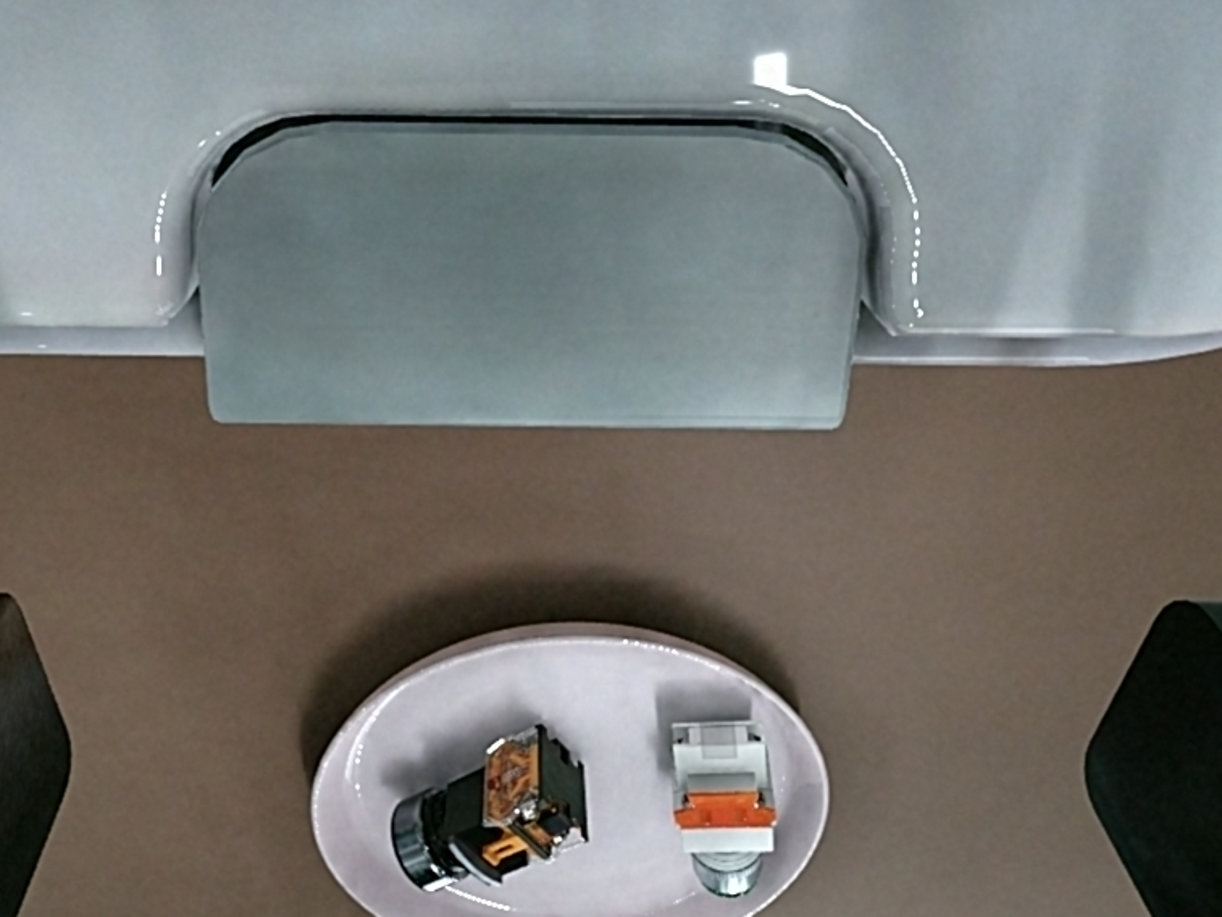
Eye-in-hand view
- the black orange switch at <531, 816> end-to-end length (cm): 7
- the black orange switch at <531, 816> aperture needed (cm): 4
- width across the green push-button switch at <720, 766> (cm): 3
